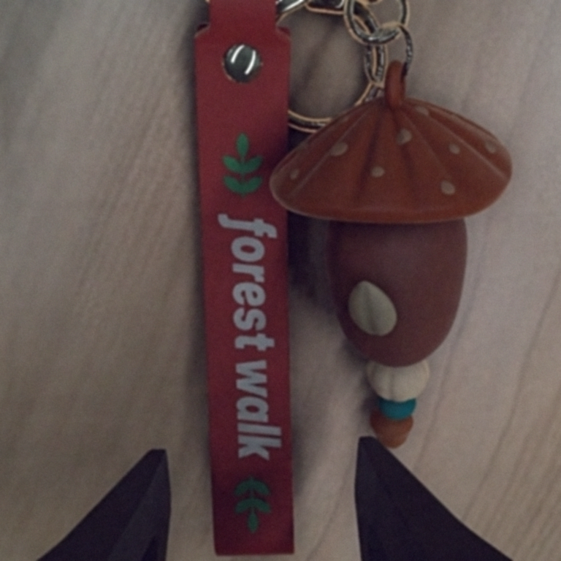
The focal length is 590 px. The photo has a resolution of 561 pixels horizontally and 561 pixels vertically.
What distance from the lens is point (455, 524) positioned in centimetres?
7.4

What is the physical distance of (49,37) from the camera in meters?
0.104

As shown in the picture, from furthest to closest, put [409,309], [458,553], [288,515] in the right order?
[288,515]
[409,309]
[458,553]

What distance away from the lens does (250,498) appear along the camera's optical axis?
11.5 cm

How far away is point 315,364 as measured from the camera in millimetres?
122

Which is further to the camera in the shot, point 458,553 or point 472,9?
point 472,9

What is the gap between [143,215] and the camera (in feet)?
0.371

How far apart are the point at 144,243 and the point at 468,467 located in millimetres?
84

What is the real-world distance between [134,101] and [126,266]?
31 mm

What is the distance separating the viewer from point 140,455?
127 millimetres

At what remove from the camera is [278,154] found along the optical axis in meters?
0.105

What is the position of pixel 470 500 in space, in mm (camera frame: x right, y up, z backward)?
(42, -49, -132)

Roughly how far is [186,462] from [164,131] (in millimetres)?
69

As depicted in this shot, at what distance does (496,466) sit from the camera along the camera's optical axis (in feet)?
0.427

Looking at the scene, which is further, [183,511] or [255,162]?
[183,511]

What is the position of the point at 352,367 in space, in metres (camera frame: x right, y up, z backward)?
(0.015, -0.018, -0.123)

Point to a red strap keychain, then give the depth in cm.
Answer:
(425, 174), 7.7 cm

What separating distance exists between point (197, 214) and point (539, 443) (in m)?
0.088
